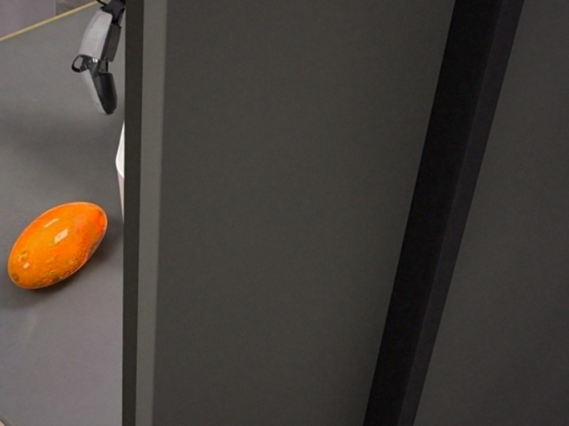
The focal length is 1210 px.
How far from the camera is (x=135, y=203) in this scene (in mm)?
496

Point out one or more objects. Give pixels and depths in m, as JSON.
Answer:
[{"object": "orange mango", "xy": [73, 233], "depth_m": 1.131}]

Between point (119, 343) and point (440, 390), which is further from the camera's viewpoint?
point (119, 343)

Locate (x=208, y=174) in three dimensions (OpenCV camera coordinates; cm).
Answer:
(-3.2, -1.6, 50.0)

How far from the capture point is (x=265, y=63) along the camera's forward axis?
19.25 inches

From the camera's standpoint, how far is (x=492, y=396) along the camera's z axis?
39.04 inches

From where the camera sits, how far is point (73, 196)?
125.0 cm

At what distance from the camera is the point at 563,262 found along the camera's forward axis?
94.5cm

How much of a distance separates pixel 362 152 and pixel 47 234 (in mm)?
590

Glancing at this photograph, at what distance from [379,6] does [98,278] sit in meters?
0.687

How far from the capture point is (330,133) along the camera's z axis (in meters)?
0.560

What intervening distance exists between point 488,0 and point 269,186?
0.448ft

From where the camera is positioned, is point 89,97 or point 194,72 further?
point 89,97

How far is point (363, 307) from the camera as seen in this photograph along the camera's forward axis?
2.280ft

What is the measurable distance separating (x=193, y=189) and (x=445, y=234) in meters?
0.208

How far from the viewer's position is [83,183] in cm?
126.6

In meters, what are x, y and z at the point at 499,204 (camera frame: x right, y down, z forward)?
(0.138, -0.005, 0.773)

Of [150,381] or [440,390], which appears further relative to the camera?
[440,390]
